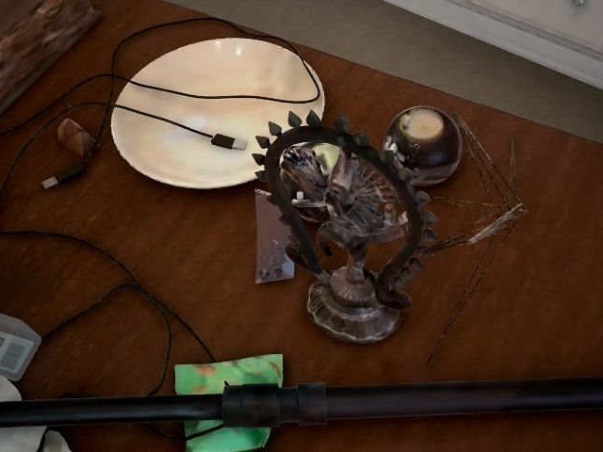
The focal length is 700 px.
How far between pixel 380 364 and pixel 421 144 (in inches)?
8.09

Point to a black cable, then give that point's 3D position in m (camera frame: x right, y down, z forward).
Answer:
(221, 140), at (-0.082, -0.088, 0.723)

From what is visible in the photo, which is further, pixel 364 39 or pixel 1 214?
pixel 364 39

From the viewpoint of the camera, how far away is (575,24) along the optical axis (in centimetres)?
176.0

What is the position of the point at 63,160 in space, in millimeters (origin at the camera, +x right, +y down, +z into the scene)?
(-250, -69, 742)

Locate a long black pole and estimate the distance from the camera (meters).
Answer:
(539, 394), 0.513 meters

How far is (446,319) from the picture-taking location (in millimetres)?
593

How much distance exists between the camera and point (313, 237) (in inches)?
25.83

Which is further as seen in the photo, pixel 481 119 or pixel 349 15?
pixel 349 15

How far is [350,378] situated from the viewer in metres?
0.569

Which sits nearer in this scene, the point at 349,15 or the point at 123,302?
the point at 123,302

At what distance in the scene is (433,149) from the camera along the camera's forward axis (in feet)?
2.098

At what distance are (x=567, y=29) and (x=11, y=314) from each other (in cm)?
160.2

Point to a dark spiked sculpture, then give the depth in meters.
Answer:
(353, 318), 0.577 meters

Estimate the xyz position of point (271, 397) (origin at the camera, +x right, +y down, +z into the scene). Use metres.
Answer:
(-0.022, 0.125, 0.509)

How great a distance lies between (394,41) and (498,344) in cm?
156.9

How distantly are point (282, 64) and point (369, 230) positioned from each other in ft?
1.129

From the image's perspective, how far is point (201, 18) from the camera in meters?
0.864

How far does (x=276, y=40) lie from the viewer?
83.3 centimetres

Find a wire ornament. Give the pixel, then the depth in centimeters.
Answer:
[438, 247], 47.4 centimeters

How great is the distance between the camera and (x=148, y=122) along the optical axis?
0.750m
